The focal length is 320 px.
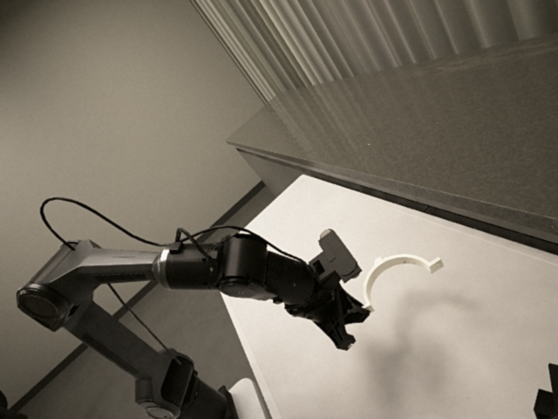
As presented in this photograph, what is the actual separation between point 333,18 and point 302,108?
41.9 centimetres

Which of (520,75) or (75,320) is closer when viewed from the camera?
(75,320)

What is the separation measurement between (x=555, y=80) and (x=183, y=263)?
0.752 metres

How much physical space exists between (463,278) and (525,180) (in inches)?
7.16

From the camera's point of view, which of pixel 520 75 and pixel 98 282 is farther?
pixel 520 75

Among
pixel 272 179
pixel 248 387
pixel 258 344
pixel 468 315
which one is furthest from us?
pixel 272 179

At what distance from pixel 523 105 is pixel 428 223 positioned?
0.933 ft

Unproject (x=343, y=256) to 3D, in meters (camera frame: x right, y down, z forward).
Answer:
(0.083, 0.060, 0.417)

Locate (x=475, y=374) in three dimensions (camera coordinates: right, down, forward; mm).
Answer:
(264, 222, 432)

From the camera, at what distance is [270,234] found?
108.3cm

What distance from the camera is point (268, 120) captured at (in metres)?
1.965

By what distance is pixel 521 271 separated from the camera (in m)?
0.494

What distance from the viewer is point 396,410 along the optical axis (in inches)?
18.10

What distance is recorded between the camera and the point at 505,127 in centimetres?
60.9

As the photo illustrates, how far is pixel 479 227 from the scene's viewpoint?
24.80 inches

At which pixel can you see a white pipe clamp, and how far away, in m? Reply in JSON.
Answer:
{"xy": [372, 273], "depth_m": 0.534}

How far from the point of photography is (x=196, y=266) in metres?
0.367

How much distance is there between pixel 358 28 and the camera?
139.2 cm
